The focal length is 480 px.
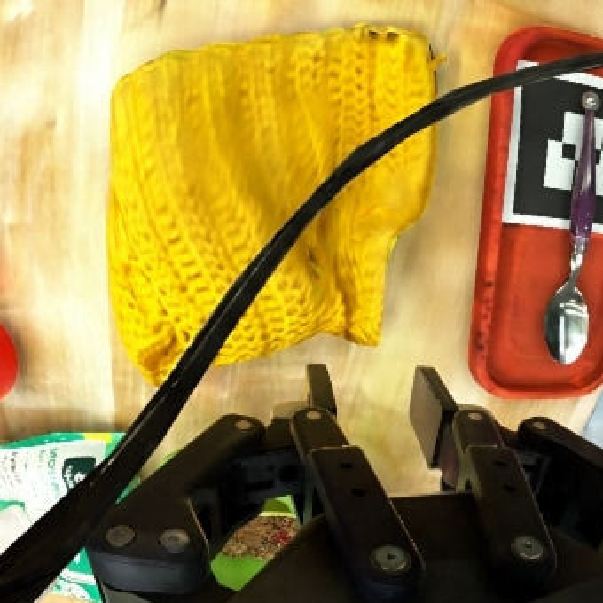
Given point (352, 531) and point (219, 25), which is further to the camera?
point (219, 25)

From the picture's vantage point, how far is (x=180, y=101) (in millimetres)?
202

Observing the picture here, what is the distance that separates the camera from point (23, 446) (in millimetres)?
303

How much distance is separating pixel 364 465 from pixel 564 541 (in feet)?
0.150

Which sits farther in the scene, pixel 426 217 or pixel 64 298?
pixel 64 298

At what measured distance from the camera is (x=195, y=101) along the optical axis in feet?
0.671

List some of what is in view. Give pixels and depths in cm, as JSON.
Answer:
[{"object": "purple handled spoon", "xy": [563, 309], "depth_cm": 27.9}]

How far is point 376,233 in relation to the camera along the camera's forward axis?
0.228 meters

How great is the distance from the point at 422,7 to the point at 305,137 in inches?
4.09

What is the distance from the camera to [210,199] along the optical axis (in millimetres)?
202

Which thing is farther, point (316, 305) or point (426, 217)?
point (426, 217)

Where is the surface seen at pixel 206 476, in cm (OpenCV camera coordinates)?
(-2.0, 3.7, 9.5)

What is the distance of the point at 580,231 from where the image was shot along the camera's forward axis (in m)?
0.248

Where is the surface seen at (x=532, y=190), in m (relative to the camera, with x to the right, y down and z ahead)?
(0.135, -0.069, 0.256)

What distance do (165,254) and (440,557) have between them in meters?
0.171

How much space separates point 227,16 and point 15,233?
18.7cm

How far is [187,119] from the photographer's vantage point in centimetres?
20.1

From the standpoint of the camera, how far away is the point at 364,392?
313mm
